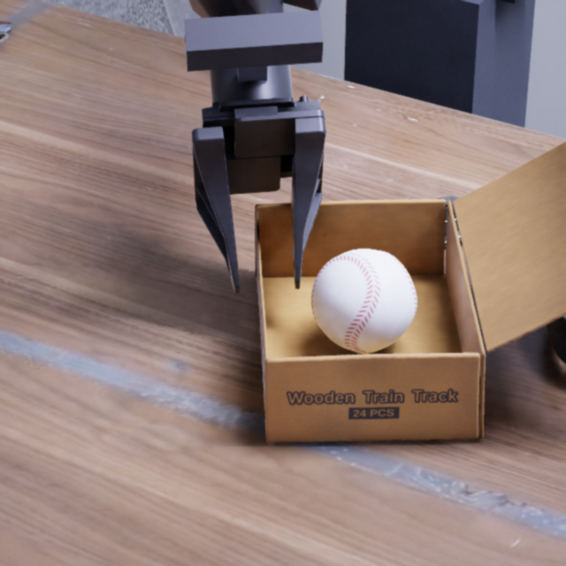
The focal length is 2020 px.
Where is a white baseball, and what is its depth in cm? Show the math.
Pixel: (352, 296)
Edge pixels: (317, 323), (410, 277)
Apparent span = √((410 - 317)² + (323 - 277)²) = 104 px
Actual span ≈ 7.1 cm
Depth = focal length × actual span / apparent span = 2020 × 7.1 / 104 = 137.9 cm
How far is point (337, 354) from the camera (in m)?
1.400
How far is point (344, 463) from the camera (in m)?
1.301
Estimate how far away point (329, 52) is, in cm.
282.3
